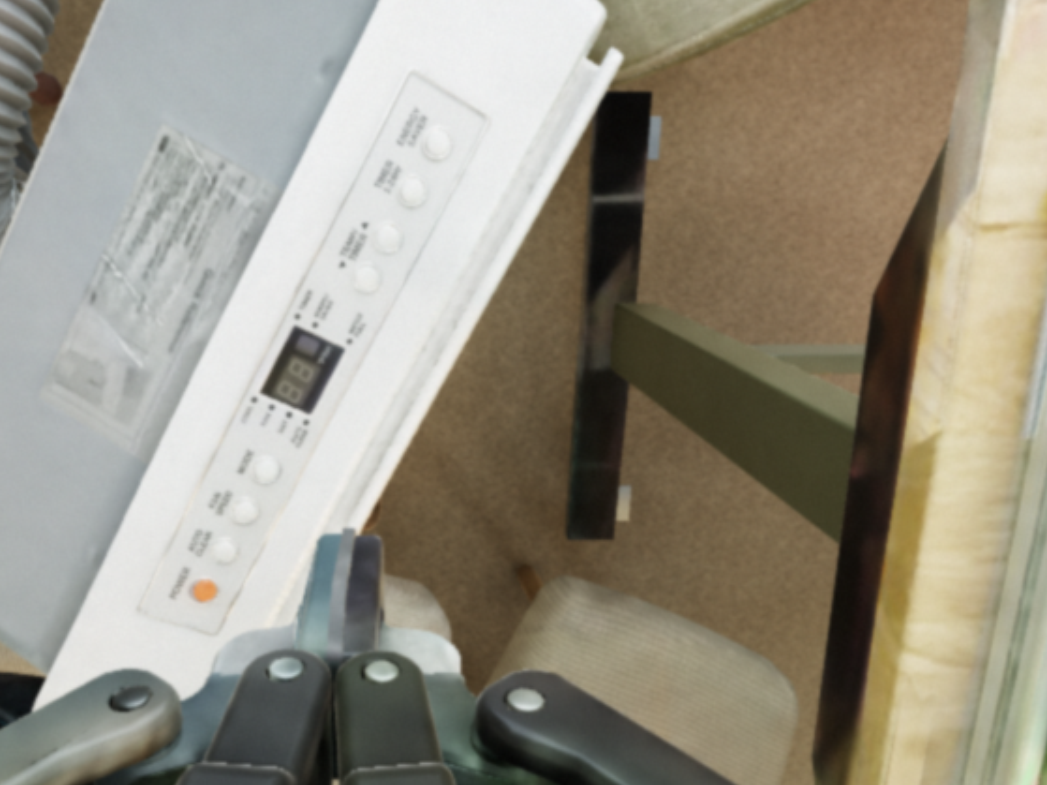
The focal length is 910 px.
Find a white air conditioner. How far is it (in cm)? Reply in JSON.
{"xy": [426, 92], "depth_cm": 42.8}
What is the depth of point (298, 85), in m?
0.44
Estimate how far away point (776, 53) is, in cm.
124.4
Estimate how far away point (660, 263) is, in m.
1.31
